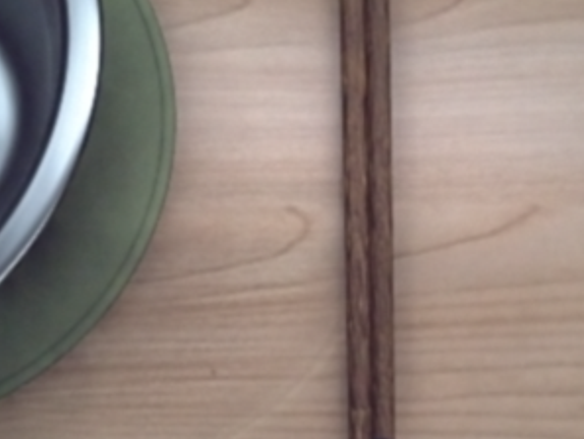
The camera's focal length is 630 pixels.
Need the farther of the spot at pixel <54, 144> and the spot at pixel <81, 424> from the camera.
The spot at pixel <81, 424>.

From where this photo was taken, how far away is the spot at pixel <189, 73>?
Roughly 177 mm.

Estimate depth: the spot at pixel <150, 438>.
Roughly 162 mm.

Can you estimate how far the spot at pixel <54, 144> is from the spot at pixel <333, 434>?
Roughly 100 mm.

